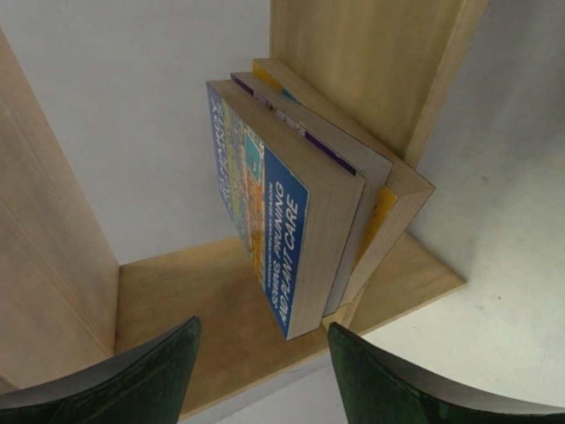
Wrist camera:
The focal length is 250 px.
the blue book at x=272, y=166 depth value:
13cm
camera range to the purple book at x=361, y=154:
12cm
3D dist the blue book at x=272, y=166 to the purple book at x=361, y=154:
4cm
